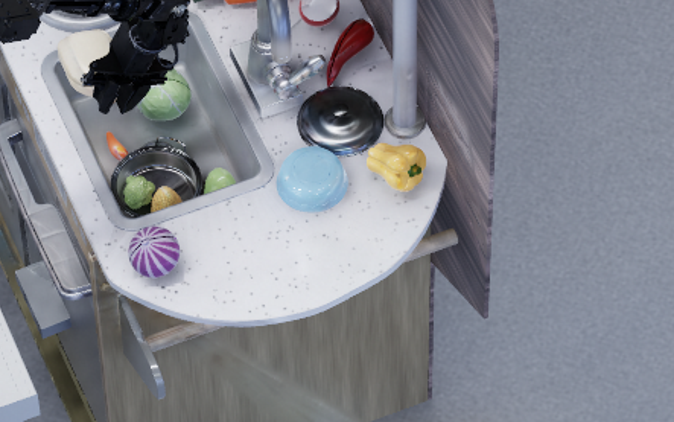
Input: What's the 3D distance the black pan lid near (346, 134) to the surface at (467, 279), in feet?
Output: around 0.7 feet
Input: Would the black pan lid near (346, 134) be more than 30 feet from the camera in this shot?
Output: no
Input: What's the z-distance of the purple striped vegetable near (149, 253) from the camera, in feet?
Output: around 13.7 feet
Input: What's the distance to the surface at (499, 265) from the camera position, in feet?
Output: around 16.0 feet
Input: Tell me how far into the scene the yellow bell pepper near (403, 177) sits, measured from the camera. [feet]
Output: around 13.9 feet
